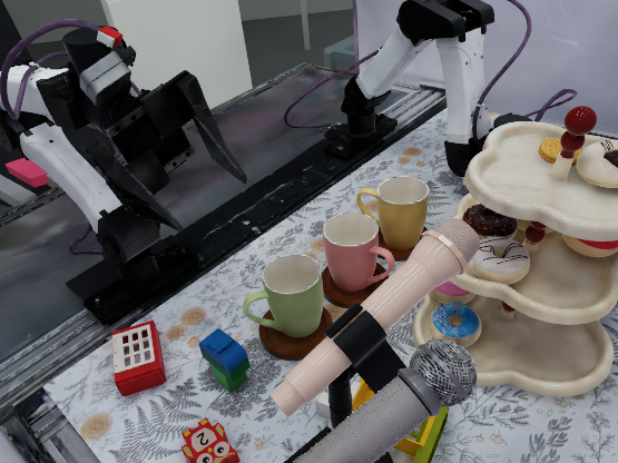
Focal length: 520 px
(1) Roughly how far is the red owl toy at 200,443 from the silver microphone at 432,376 in the actual scene? Use m.
Solution: approximately 0.374 meters
(2) please estimate depth for the point at 472,131
Use m.
Solution: approximately 0.890 meters
(3) The silver microphone at 432,376: more than 0.2 meters from the lens or not?
Solution: yes
(4) how far apart the pink cup at 344,265 and the pink microphone at 447,252
Use m.
Solution: approximately 0.317 meters
(5) Report the depth value at the pink microphone at 447,252. Use m.
Solution: approximately 0.459 meters
